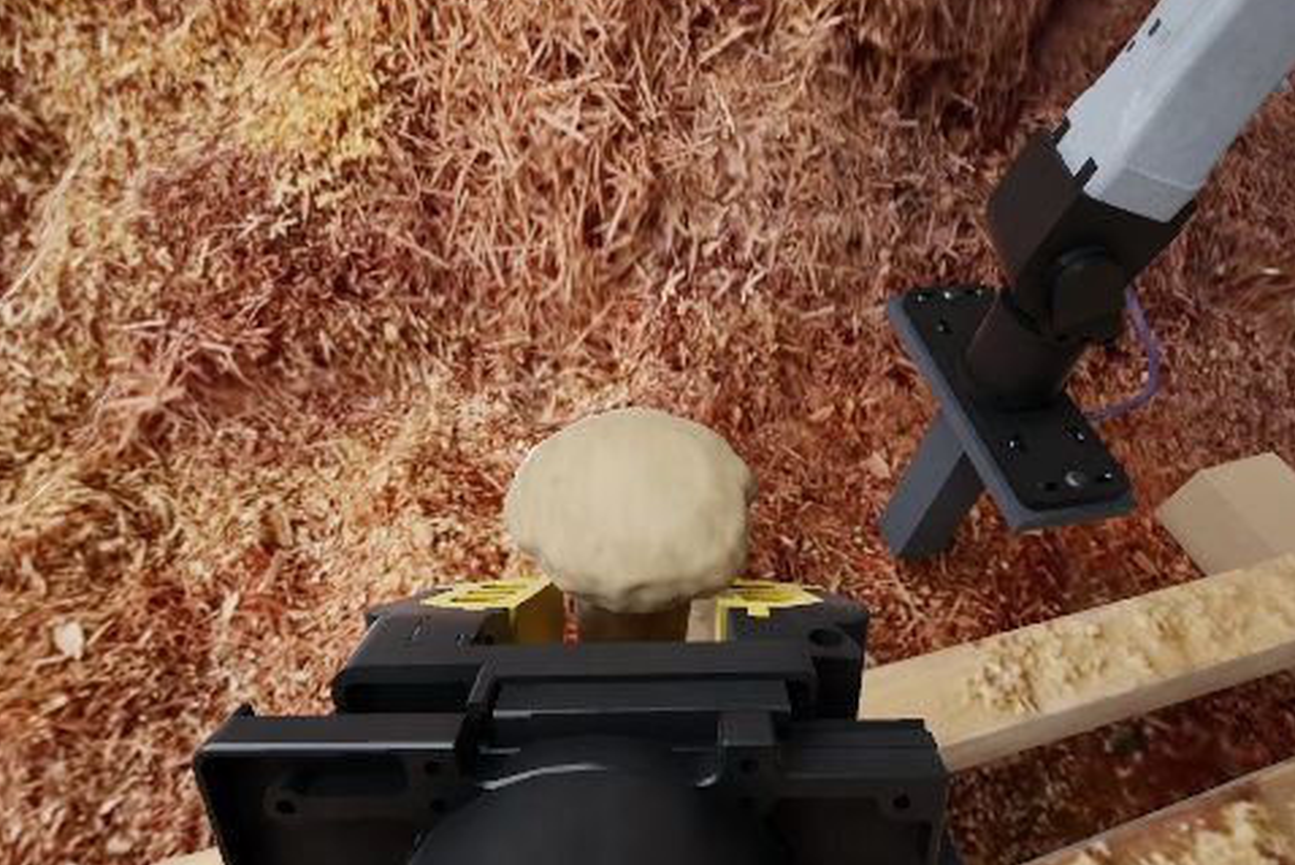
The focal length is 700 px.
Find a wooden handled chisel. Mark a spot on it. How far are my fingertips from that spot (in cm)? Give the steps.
Where the fingertips would meet: at (635, 604), depth ≈ 19.0 cm
Wooden handled chisel: at (654, 486), depth ≈ 13.7 cm
Ahead = object depth − fingertip depth = 13.7 − 19.0 = -5.3 cm
Right of the fingertips ≈ 0.6 cm
Down from the fingertips ≈ -2.9 cm
Straight-line distance = √(ahead² + right² + down²) = √((-5.3)² + 0.6² + (-2.9)²) = 6.1 cm
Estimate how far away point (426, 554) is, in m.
0.53
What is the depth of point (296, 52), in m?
0.62
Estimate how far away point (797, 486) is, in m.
0.66
